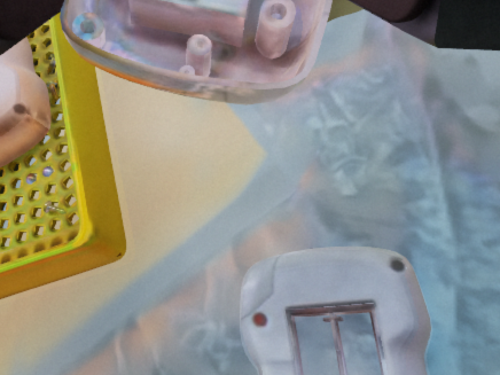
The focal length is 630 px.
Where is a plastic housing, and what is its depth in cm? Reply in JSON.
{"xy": [268, 342], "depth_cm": 18.1}
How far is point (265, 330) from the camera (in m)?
0.183
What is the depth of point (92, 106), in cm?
23.4
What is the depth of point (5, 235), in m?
0.233
